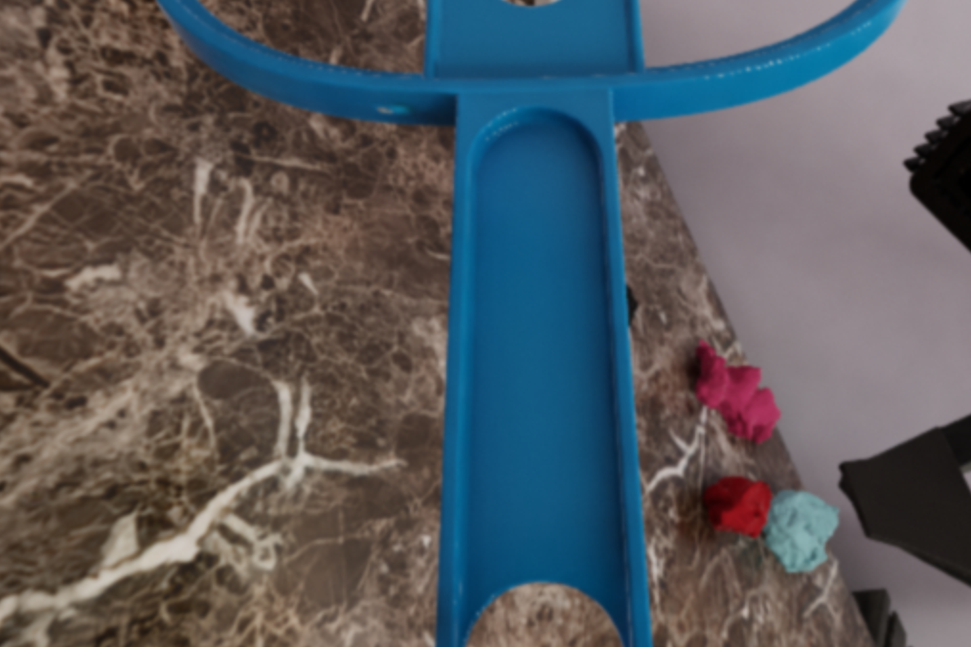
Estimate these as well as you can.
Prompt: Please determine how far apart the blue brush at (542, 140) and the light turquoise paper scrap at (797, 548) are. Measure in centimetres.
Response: 48.7 centimetres.

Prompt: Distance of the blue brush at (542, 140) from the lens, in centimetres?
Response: 9.9 centimetres.

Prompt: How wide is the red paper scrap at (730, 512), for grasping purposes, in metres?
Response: 0.035 metres.

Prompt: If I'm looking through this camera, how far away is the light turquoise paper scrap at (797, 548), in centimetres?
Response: 51.2 centimetres.

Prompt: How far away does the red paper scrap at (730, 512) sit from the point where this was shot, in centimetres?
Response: 45.9 centimetres.

